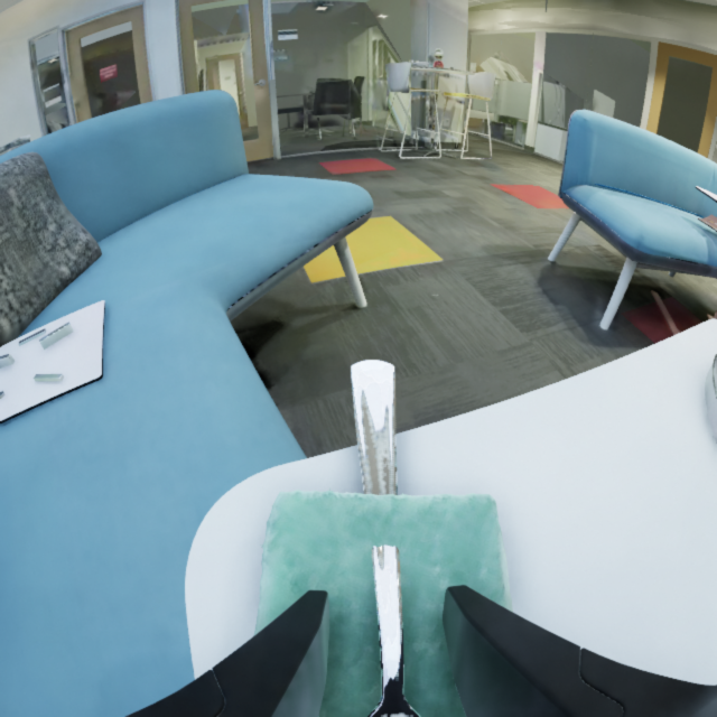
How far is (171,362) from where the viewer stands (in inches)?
15.76

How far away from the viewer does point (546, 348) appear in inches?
43.28

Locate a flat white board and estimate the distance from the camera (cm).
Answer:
[37,364], 37.5 cm

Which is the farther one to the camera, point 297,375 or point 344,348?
point 344,348

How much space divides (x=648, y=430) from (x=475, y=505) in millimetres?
103

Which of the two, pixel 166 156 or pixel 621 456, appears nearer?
pixel 621 456

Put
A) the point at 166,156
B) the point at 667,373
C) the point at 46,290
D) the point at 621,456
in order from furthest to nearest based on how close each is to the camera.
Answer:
the point at 166,156, the point at 46,290, the point at 667,373, the point at 621,456

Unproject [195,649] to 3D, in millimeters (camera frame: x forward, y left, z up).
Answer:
(68, 44, -79)

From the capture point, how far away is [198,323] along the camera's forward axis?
1.568 feet

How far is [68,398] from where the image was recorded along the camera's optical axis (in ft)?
1.12

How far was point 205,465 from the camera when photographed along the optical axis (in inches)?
11.77

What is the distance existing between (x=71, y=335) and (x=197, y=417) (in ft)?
0.97

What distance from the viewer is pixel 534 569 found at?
85mm

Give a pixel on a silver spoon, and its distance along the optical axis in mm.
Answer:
(381, 396), 126 mm

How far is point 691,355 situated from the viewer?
0.510 ft

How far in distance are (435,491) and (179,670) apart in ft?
0.79

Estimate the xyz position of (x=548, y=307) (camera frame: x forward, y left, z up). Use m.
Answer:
(1.284, -0.755, 0.203)

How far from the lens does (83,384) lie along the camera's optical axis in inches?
14.01

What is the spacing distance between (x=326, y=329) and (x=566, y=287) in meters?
1.09
